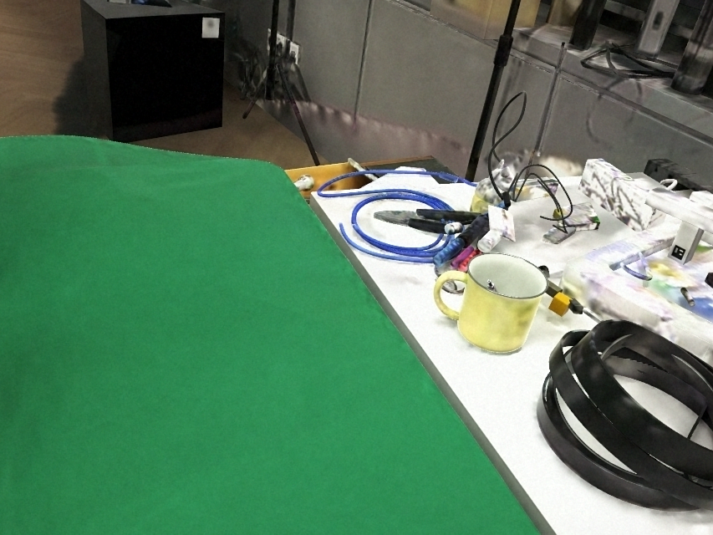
Q: Estimate, in the real 3D scene, the distance from the black coiled band @ (648, 425) to the black strap @ (597, 477).
A: approx. 0.078 m
Q: Estimate, in the real 3D scene, the distance from the surface at (420, 430) to the yellow mug @ (488, 315).
A: approx. 0.188 m
Q: Estimate, in the real 3D scene, the distance from the surface at (221, 249) to the surface at (118, 466).
A: approx. 0.362 m
Q: Estimate, in the real 3D scene, the distance from the surface at (13, 357) to the surface at (456, 350).
A: approx. 0.472 m
Q: Estimate, in the real 3D scene, the distance from the surface at (175, 340) to the surface at (447, 495).
A: approx. 0.319 m
